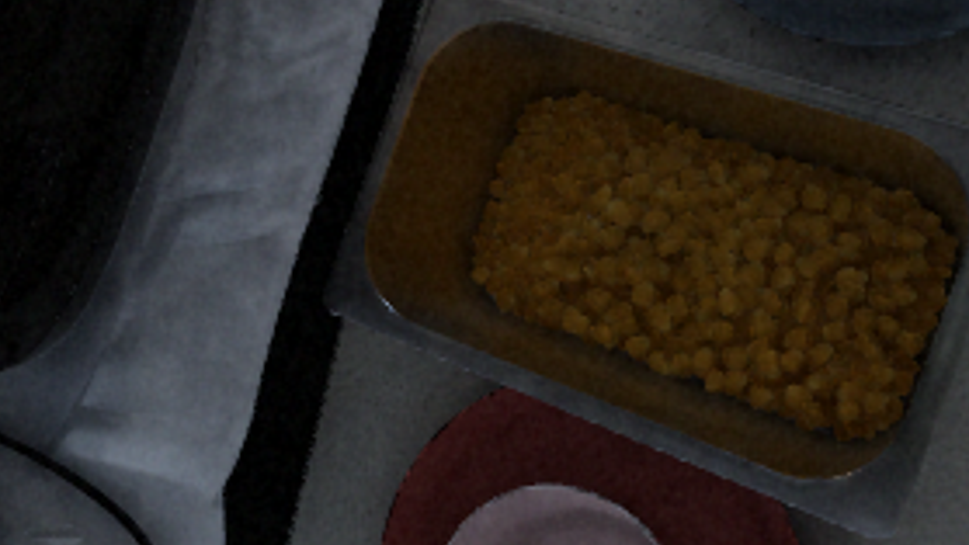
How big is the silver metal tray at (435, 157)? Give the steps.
Actual size ≈ 25.6 cm
Edges: (379, 134), (964, 346)
Size in pixels = √((964 − 379)² + (346 − 134)²) = 622 px
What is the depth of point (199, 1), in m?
0.906
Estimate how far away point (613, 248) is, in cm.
74.9
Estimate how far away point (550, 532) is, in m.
0.757
